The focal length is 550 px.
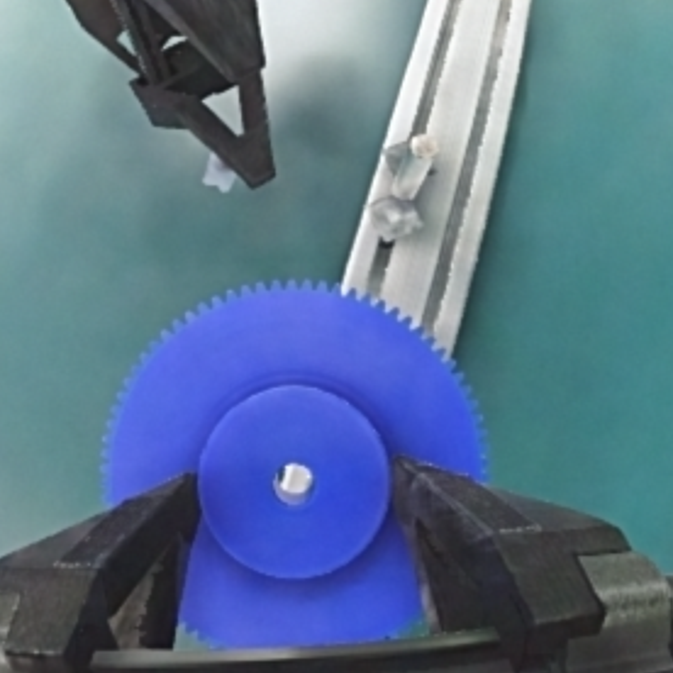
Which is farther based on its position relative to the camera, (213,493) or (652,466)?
(652,466)

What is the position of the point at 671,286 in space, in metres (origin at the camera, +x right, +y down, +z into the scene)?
(0.212, -0.043, 0.309)

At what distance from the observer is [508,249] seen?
304 mm

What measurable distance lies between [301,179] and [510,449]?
0.189 m

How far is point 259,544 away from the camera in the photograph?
0.146 meters

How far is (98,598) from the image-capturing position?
0.249ft

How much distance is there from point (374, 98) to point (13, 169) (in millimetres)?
223

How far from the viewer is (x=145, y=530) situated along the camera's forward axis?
0.102m

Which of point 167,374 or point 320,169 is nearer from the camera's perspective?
point 167,374

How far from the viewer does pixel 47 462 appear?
0.272 m

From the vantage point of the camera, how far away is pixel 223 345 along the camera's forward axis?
16.4 centimetres

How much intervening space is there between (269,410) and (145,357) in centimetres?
4.4

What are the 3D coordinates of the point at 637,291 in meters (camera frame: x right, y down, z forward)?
(0.184, -0.037, 0.306)

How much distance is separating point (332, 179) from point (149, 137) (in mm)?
111

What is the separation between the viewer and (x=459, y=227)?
0.282m

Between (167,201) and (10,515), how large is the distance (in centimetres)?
20.2

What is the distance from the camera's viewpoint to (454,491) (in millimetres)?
106

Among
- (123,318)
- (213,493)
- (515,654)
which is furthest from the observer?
(123,318)

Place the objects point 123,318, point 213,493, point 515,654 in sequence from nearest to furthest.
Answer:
1. point 515,654
2. point 213,493
3. point 123,318

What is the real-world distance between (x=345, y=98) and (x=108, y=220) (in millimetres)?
154

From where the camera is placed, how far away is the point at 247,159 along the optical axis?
0.745 ft

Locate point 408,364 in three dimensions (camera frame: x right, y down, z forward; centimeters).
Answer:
(2.2, 0.8, 16.6)

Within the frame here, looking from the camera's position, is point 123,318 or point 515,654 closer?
point 515,654
